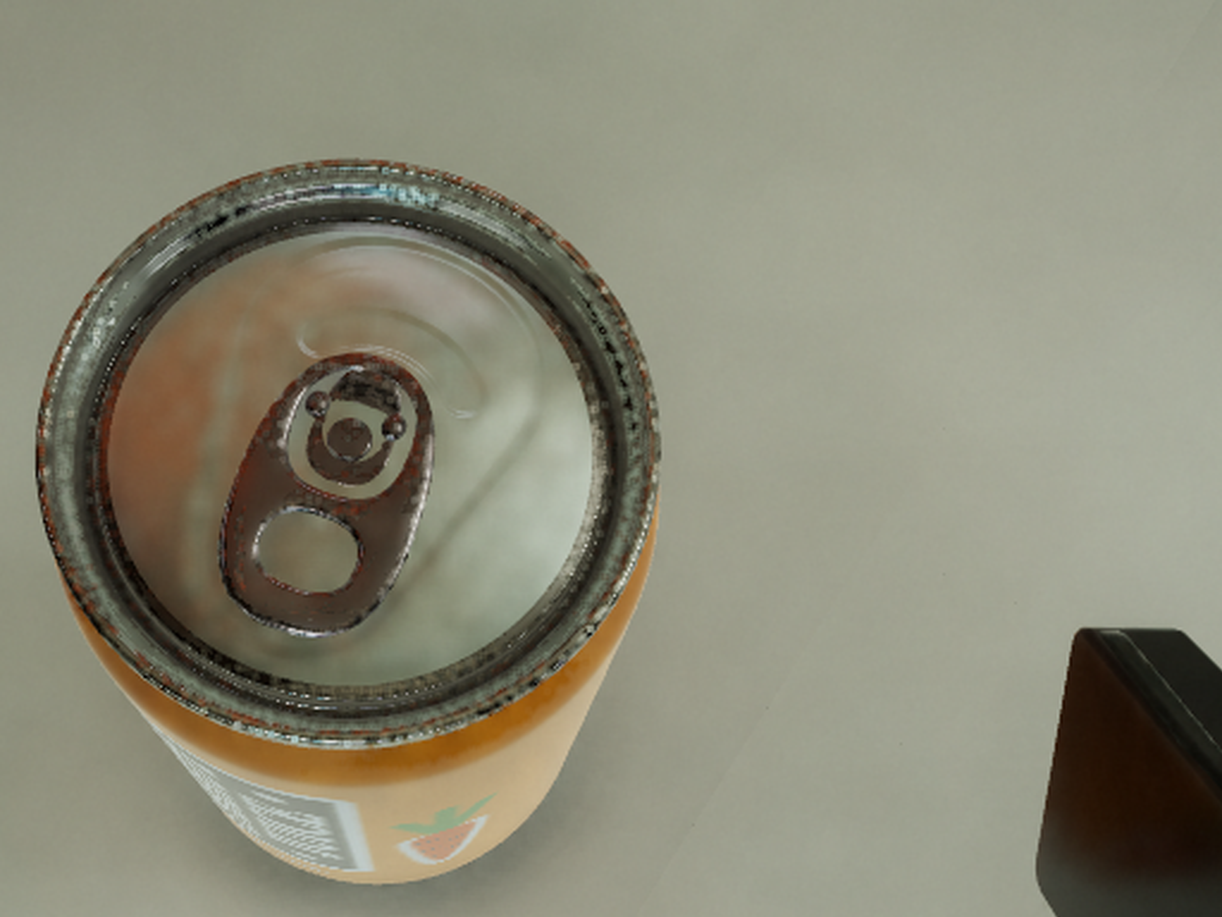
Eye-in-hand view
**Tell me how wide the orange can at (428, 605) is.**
5.5 cm

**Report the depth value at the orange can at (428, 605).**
13.9 cm

